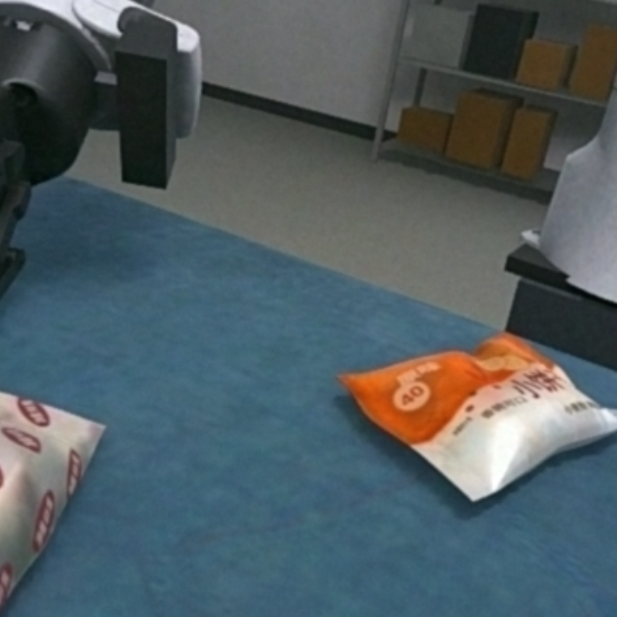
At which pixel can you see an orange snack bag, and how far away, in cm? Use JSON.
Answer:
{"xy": [444, 412], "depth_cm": 37.8}

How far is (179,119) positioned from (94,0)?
0.247 ft

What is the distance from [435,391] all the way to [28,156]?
232 mm

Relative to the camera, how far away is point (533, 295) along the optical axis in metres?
0.624

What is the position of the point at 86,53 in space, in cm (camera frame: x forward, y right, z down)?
(42.0, -11.5, -13.2)

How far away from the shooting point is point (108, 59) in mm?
424

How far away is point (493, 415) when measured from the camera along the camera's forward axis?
372mm

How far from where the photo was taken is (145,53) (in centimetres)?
38.7

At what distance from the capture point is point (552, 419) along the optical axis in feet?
1.250

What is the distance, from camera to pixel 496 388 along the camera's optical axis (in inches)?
15.36

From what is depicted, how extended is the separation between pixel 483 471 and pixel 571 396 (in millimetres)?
73

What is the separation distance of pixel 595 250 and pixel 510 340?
17.3cm

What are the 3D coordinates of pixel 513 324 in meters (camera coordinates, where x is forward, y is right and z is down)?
(0.639, 0.158, 0.012)

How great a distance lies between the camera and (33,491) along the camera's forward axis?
0.273 meters

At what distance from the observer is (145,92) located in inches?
15.91
